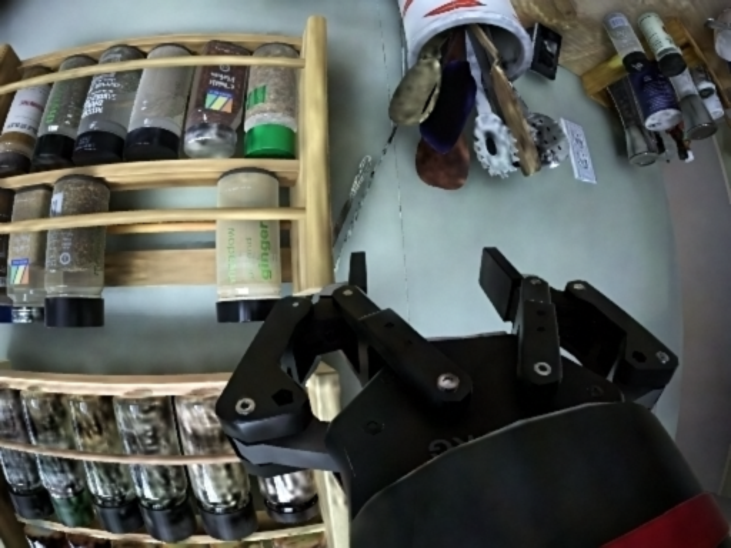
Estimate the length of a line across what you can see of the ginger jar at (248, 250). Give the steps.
Actual span ≈ 5.2 cm
Edges: (248, 219), (248, 299)
Span in the image = 299 - 219 = 80 px
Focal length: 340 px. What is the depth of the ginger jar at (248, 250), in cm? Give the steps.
Depth = focal length × actual span / span in the image = 340 × 5.2 / 80 = 22.1 cm
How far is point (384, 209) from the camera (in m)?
0.336
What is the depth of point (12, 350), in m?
0.191
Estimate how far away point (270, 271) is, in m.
0.217
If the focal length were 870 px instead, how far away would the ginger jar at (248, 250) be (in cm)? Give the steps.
Depth = focal length × actual span / span in the image = 870 × 5.2 / 80 = 56.5 cm
